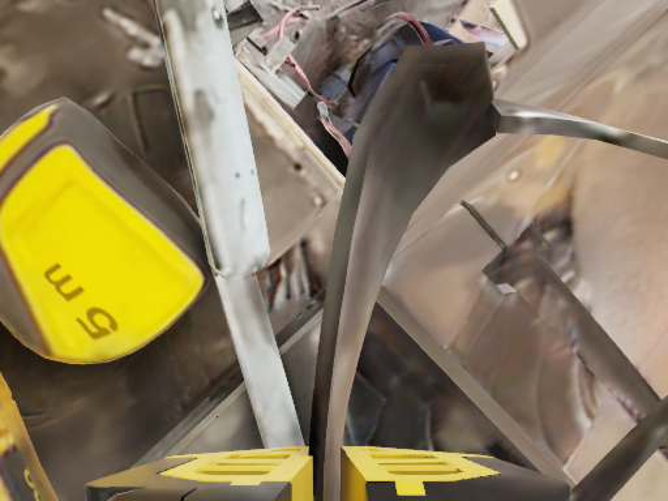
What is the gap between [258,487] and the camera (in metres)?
0.079

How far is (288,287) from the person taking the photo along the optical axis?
0.296 metres

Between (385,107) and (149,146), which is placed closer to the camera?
(385,107)

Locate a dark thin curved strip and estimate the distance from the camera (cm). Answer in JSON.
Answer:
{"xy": [437, 123], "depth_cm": 12.3}

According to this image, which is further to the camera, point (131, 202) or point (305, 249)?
point (305, 249)

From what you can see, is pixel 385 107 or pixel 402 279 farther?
pixel 402 279

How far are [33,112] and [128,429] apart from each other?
5.90 inches

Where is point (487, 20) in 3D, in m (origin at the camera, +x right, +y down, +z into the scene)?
(0.259, -0.388, 1.136)

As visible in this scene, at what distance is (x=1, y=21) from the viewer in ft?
0.810

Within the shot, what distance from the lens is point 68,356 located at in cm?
24.6

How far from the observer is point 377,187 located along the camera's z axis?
0.117m

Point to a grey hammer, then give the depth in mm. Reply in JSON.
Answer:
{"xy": [223, 222], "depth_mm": 231}

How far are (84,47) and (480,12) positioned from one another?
0.997m

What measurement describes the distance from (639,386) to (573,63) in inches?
4.94

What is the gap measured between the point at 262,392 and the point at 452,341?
0.073 metres

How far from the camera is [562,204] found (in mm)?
220

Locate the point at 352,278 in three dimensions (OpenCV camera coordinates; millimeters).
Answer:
(3, 5, 121)

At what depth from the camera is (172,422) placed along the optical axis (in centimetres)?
30.9

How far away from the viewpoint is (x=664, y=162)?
222mm
